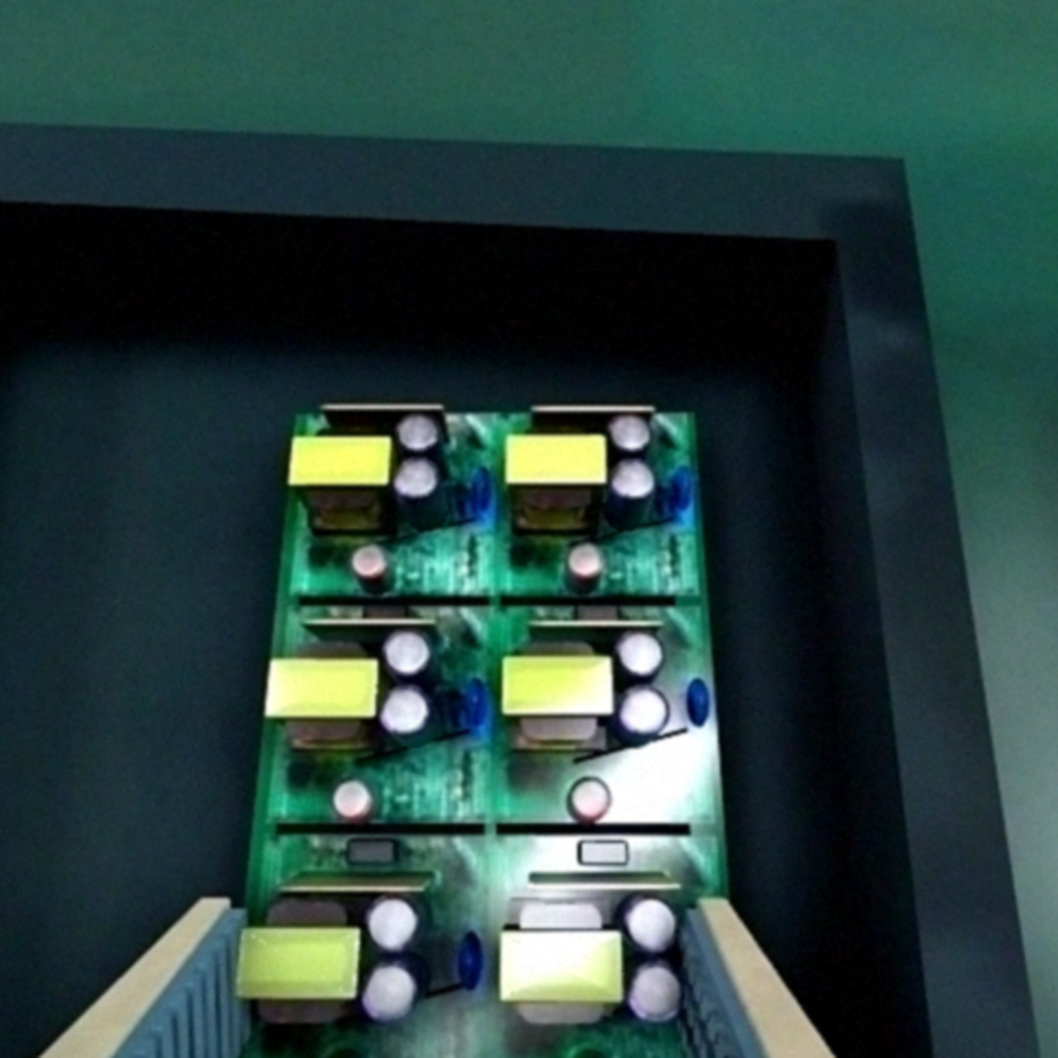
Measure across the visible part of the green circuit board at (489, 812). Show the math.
Physical span: about 7.7 cm
Opposite edges: (254, 812), (722, 812)
Apparent span = 722 - 254 = 468 px
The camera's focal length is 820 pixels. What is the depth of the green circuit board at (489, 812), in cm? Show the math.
Depth = focal length * physical span / apparent span = 820 * 7.7 / 468 = 13.5 cm
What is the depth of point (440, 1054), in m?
0.123
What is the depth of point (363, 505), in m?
0.140
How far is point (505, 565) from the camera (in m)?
0.149
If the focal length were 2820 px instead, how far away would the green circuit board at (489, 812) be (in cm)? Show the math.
Depth = focal length * physical span / apparent span = 2820 * 7.7 / 468 = 46.4 cm
